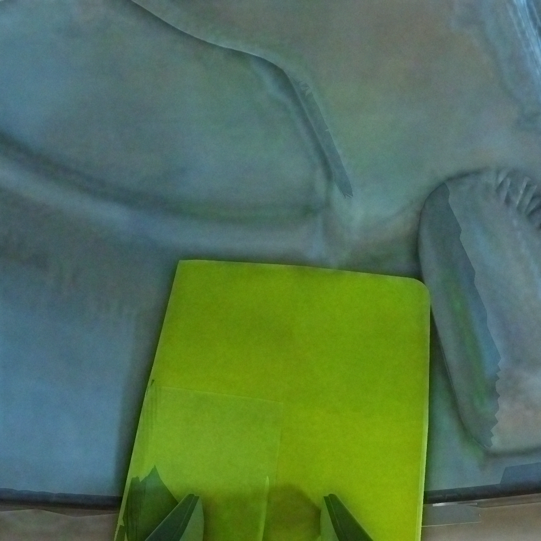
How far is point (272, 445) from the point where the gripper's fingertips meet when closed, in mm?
13

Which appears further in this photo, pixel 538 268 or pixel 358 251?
pixel 358 251

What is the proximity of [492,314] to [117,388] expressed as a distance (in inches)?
3.69

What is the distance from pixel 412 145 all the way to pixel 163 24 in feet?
0.208

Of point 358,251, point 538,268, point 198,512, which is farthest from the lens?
point 358,251

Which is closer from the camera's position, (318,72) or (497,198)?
(318,72)

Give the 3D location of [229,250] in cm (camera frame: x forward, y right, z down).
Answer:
(16.3, -1.3, -0.6)

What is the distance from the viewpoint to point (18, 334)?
0.127 meters

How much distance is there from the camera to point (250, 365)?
0.400 feet

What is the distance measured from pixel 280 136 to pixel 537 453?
0.101 m

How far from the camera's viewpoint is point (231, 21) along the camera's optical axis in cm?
9.8

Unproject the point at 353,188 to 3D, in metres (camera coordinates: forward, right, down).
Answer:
(0.135, 0.022, -0.022)

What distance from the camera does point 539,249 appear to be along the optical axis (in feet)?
0.429

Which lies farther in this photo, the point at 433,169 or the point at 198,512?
the point at 433,169

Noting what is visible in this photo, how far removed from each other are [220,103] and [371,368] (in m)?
0.076

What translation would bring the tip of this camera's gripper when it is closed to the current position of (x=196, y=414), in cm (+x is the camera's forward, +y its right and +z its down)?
(0.9, -1.5, -1.7)

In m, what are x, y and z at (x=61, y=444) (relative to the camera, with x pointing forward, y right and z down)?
(0.121, -0.050, 0.041)

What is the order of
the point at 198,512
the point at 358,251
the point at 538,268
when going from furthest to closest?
the point at 358,251
the point at 538,268
the point at 198,512

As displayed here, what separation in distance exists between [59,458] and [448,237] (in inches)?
4.24

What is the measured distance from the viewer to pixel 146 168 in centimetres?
14.8

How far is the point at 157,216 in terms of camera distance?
15.8 centimetres

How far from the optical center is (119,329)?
0.463ft

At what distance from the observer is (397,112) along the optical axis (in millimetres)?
115

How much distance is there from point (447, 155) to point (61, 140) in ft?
0.332

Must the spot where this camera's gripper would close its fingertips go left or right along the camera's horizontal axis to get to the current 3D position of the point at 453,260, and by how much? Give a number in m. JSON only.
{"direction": "right", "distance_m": 0.047}

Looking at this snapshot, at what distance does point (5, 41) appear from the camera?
0.380 feet
